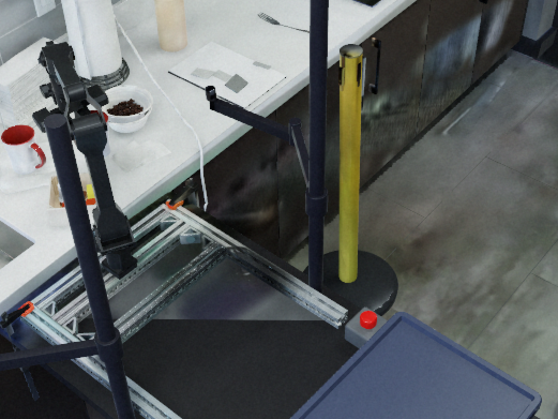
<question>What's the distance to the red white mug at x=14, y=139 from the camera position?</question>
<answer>2.56 m</answer>
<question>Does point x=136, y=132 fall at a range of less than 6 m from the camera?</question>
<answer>yes</answer>
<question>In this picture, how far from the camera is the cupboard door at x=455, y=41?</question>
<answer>3.74 m</answer>
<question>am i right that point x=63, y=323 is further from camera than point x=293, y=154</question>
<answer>no</answer>
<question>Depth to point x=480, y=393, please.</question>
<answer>1.88 m</answer>
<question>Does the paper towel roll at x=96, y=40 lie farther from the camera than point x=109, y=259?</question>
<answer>yes</answer>
